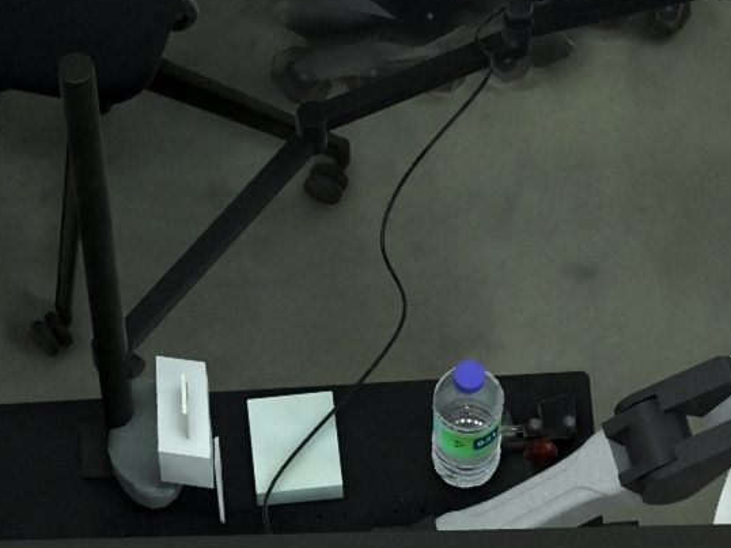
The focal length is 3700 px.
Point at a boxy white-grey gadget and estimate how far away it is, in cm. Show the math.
Location: (177, 446)
Edges: (161, 356), (161, 506)
Span in pixels = 506 − 356 = 150 px
Real span ≈ 14.8 cm
Distance from the camera = focal length × real span / span in pixels = 3700 × 14.8 / 150 = 365.1 cm
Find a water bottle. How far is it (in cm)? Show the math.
Location: (478, 449)
Edges: (433, 426), (499, 430)
Span in pixels = √((499 − 433)² + (430 − 426)²) = 66 px
Real span ≈ 6.4 cm
Distance from the camera = focal length × real span / span in pixels = 3700 × 6.4 / 66 = 358.8 cm
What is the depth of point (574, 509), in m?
3.378
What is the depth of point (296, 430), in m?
3.664
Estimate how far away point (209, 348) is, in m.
4.668
